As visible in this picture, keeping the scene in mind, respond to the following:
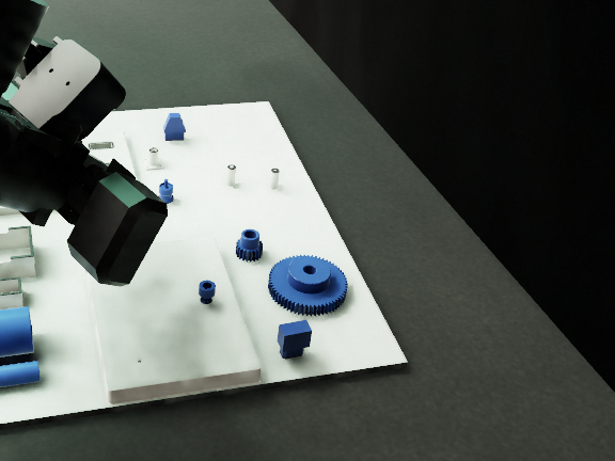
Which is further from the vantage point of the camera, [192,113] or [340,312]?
[192,113]

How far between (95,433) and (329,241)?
0.882 feet

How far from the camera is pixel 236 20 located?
3.578ft

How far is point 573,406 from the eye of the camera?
63.8 cm

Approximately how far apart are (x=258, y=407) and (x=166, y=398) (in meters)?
0.064

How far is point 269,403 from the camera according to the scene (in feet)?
1.988

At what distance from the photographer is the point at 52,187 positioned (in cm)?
54.3

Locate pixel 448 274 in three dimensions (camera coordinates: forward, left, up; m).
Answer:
(0.740, -0.118, -0.037)

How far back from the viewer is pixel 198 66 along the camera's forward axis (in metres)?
0.985

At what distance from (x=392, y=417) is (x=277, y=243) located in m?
0.194

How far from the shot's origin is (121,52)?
3.254 feet

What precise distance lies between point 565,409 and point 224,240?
297 millimetres

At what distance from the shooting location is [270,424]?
592 mm

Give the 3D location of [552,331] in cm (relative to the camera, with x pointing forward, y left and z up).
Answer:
(69.8, -19.3, -7.9)

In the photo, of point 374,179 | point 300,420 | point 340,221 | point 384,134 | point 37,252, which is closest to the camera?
point 300,420

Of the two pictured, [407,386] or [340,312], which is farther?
[340,312]

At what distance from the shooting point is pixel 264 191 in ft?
2.608
